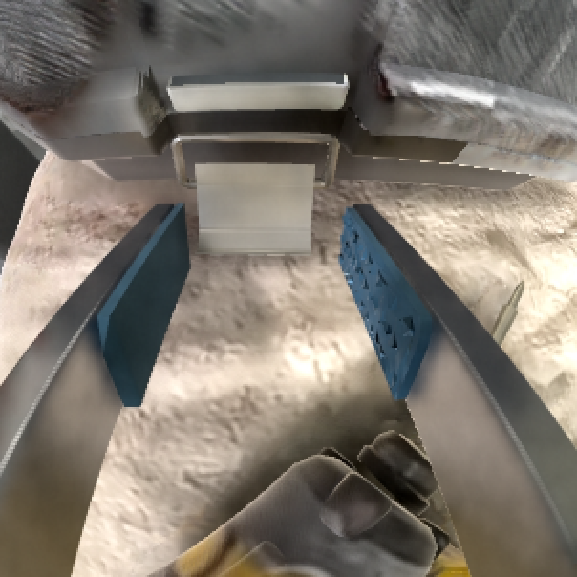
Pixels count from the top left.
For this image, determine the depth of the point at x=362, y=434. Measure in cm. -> 10.0 centimeters
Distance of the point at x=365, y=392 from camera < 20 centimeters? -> Yes
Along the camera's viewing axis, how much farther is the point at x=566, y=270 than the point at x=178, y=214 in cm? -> 3.1 centimeters
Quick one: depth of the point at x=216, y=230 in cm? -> 8.8 centimeters
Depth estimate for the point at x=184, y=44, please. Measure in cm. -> 5.0 centimeters
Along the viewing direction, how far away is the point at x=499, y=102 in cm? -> 5.7 centimeters
